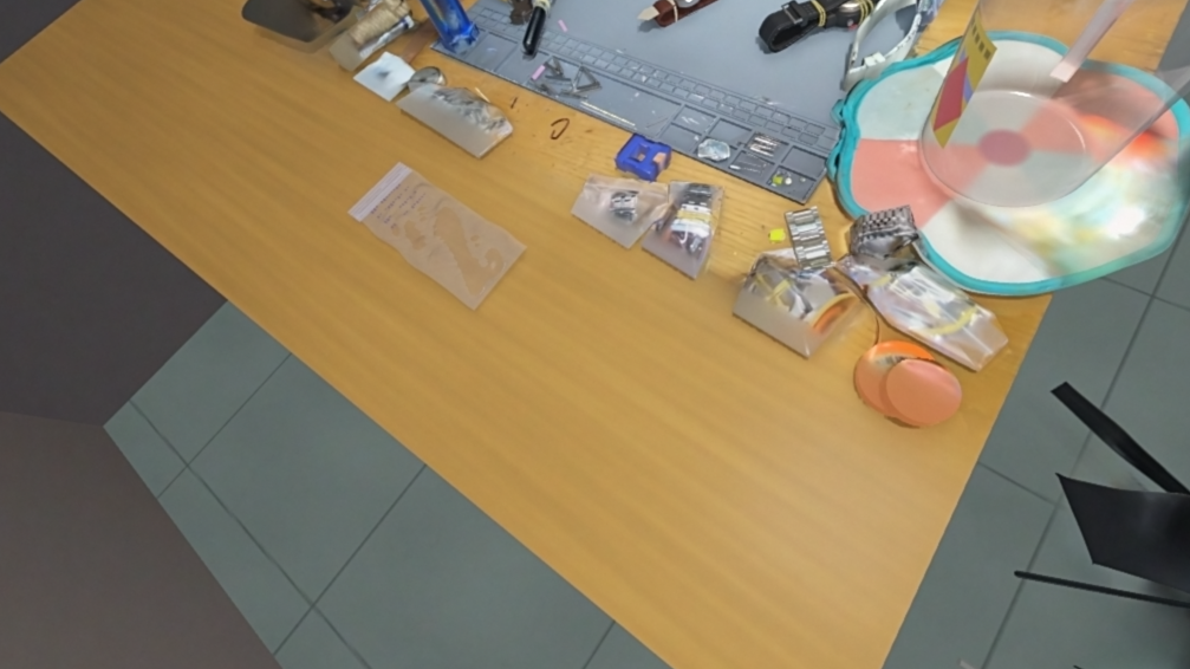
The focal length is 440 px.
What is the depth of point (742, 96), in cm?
37.4
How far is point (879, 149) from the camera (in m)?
0.33
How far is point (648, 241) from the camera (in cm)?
33.5
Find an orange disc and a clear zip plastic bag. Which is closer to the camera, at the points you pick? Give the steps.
Orange disc: pixel (883, 378), depth ≈ 27.1 cm
Clear zip plastic bag: pixel (416, 234), depth ≈ 36.7 cm
Depths: 27.1 < 36.7
Closer to the camera: orange disc
